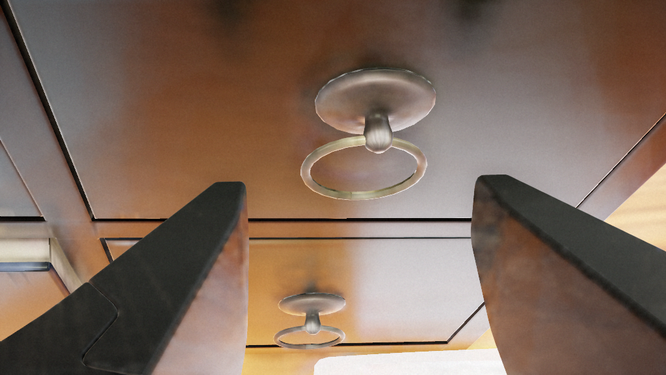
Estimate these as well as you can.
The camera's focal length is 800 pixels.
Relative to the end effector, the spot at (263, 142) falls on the left.
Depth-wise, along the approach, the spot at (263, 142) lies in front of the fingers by 0.6in.
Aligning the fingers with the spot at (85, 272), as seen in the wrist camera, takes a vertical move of 1.6in down.
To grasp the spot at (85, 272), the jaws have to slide left.
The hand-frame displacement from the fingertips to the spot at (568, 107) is 1.2in right, 0.4in up and 0.4in forward.
